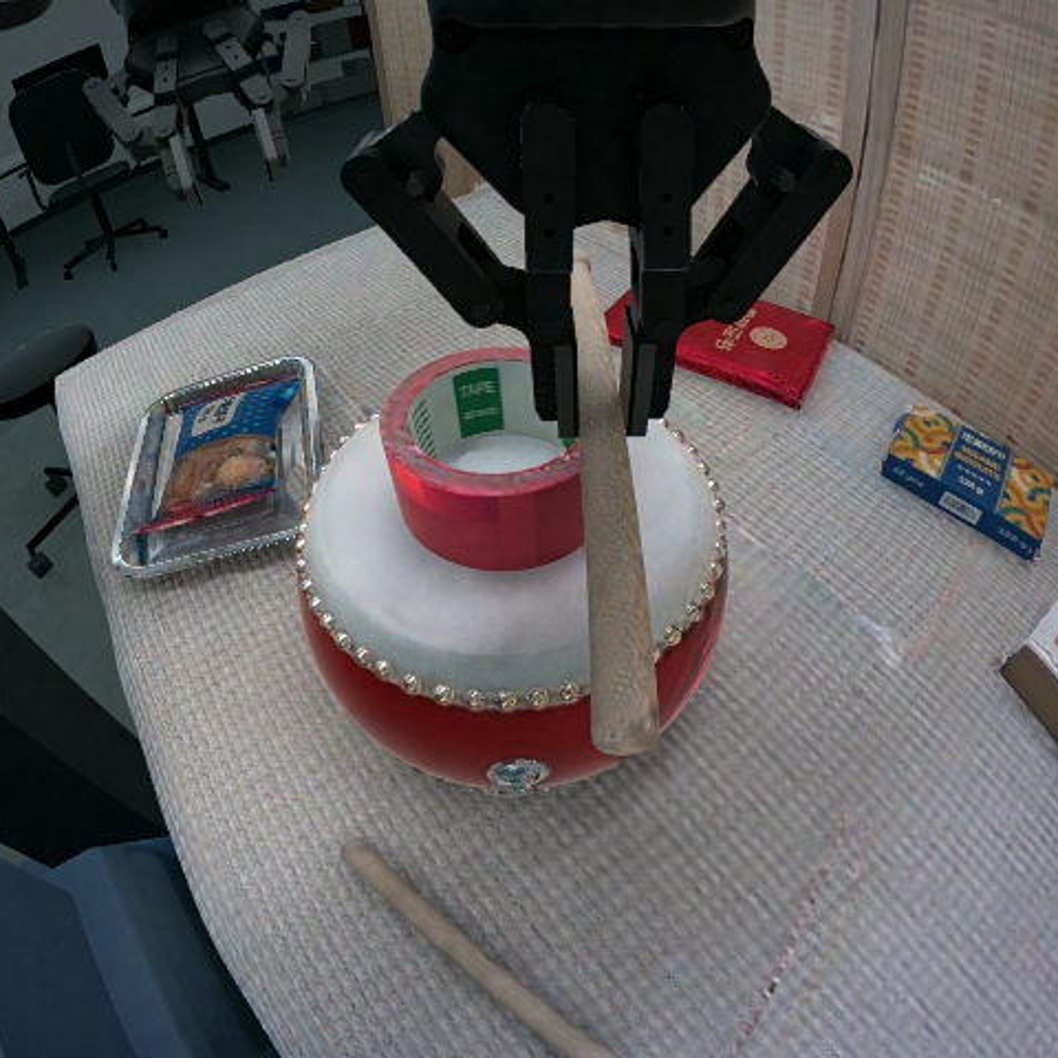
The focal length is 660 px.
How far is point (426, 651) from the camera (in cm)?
26.9
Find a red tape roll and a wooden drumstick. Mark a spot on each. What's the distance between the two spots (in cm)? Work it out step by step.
Red tape roll: at (538, 536), depth ≈ 27.0 cm
Wooden drumstick: at (605, 459), depth ≈ 18.5 cm
Difference across the image ≈ 2.4 cm
Depth difference = 27.0 − 18.5 = 8.5 cm
Total distance = √(difference across the image² + depth difference²) = √(2.4² + 8.5²) = 8.8 cm
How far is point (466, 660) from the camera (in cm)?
26.3
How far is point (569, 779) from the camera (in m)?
0.30
